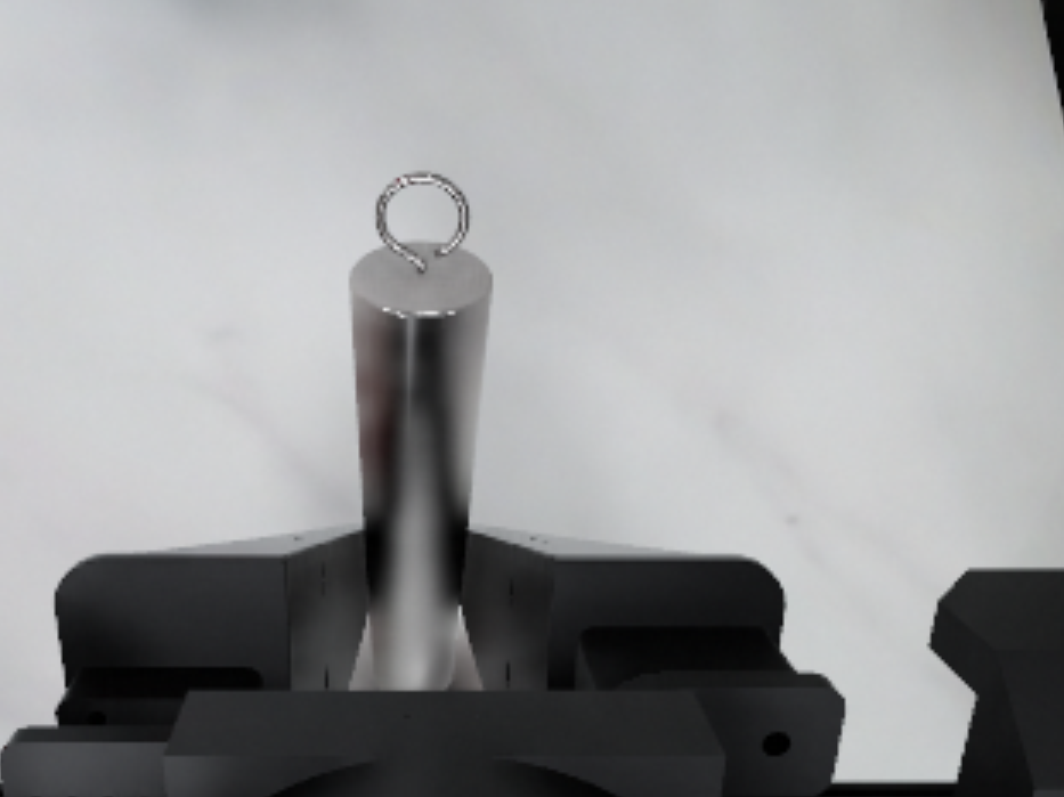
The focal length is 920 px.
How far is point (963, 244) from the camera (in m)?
0.225
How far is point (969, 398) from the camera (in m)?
0.241
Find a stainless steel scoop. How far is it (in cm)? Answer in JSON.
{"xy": [415, 466], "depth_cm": 14.2}
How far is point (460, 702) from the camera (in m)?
0.086
